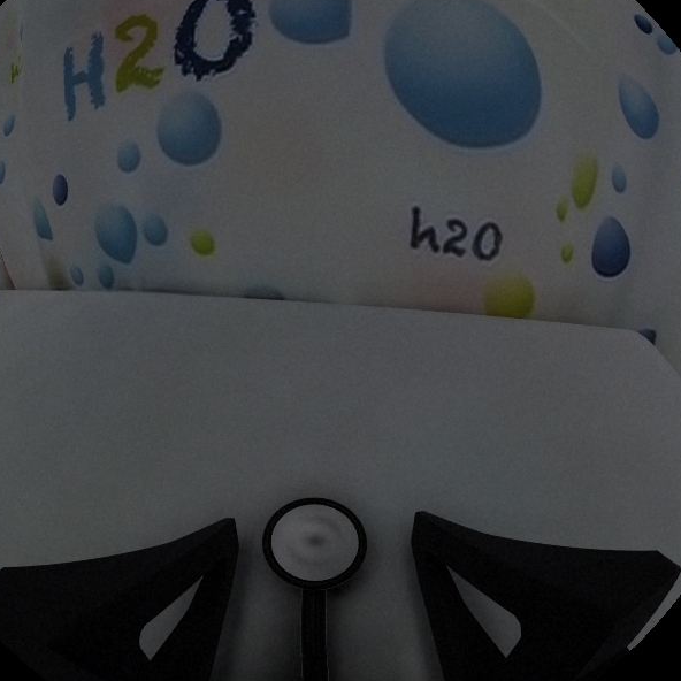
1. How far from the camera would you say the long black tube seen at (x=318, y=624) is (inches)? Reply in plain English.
Along the camera's viewing axis, the long black tube seen at (x=318, y=624) is 2.6 inches out.
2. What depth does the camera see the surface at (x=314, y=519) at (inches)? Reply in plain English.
The camera is separated from the surface at (x=314, y=519) by 3.7 inches.
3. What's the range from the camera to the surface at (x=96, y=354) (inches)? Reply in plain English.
The photo places the surface at (x=96, y=354) at a depth of 7.0 inches.
